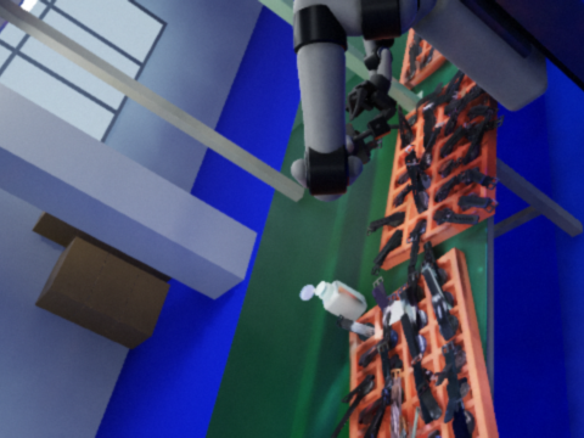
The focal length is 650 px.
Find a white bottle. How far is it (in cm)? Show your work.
Pixel: (346, 299)
Edges: (308, 284), (364, 311)
Size in the image = √((364 - 308)² + (311 - 284)²) = 62 px
Actual size ≈ 14.7 cm
Distance from the camera = focal length · actual size / size in the image = 650 · 14.7 / 62 = 154.1 cm
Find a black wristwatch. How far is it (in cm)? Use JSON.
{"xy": [394, 219], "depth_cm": 156.8}
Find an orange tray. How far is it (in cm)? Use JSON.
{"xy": [424, 354], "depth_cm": 125.7}
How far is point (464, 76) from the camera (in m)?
1.63
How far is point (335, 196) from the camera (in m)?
1.14
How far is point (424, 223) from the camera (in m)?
1.47
